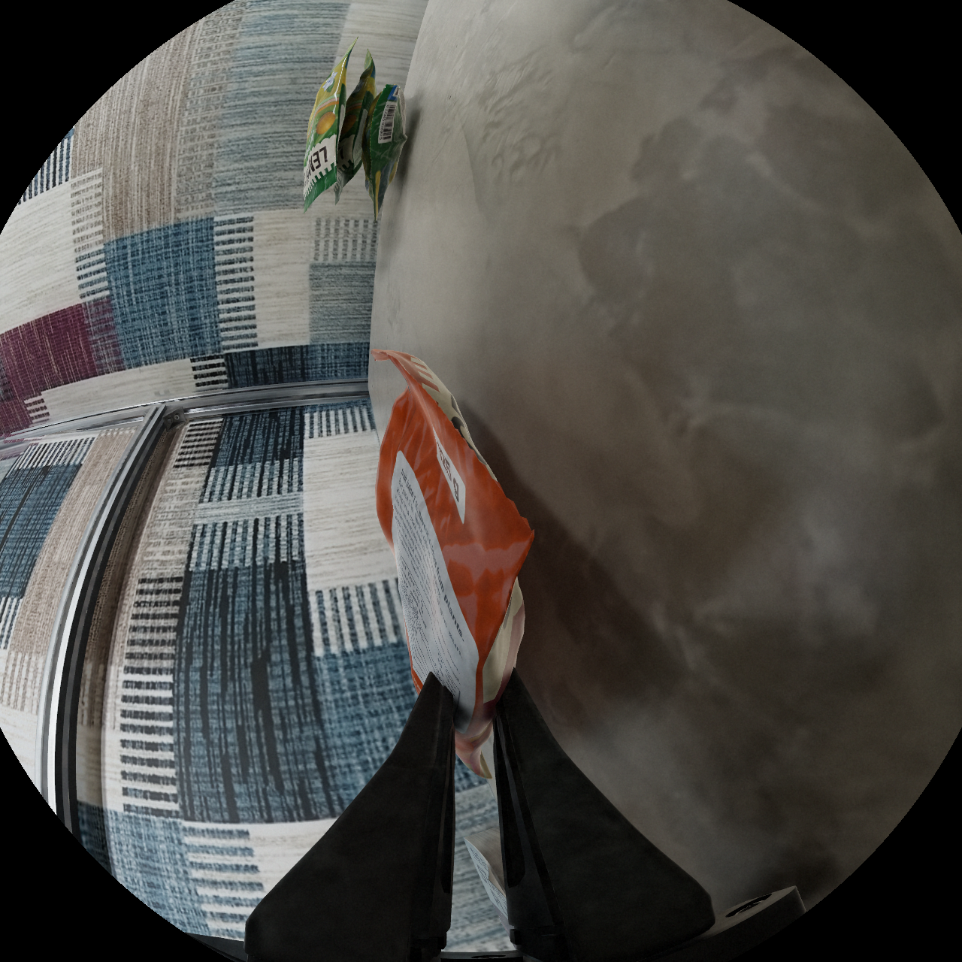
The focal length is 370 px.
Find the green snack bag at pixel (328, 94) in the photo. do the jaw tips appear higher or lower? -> In the photo, the jaw tips appear lower than the green snack bag at pixel (328, 94).
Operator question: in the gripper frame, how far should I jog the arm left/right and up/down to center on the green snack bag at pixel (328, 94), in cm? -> Shift 11.4 centimetres to the left and 31.5 centimetres up.
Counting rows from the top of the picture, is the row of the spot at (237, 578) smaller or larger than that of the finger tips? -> The row number is smaller for the spot at (237, 578).
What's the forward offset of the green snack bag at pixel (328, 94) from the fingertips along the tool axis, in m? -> 0.219 metres from the fingertips.
